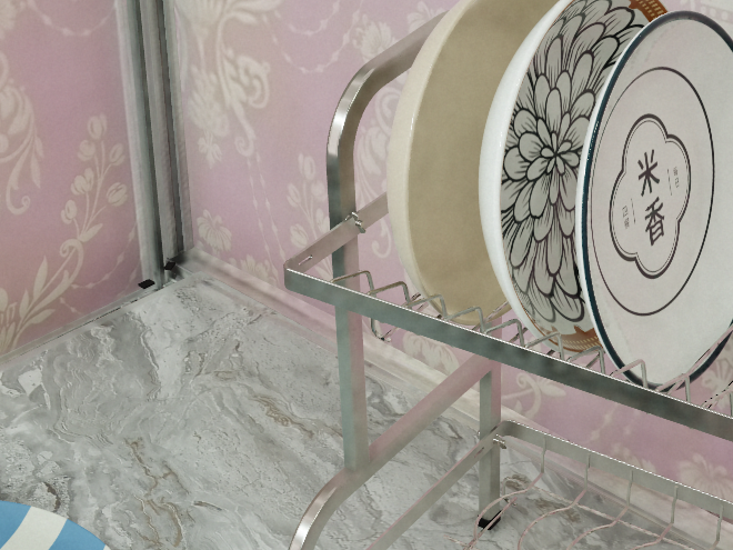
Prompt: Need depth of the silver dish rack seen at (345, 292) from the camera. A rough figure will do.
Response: 35 inches

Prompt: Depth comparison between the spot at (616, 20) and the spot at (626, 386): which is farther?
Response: the spot at (616, 20)

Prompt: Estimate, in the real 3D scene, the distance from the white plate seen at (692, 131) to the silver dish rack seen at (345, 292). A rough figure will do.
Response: 8 inches

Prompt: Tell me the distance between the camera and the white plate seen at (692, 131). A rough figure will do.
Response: 36 inches

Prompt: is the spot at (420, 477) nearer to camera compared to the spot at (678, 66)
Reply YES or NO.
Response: NO

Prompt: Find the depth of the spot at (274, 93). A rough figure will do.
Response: 56 inches

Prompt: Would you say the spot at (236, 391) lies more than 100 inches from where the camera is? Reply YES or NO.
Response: NO

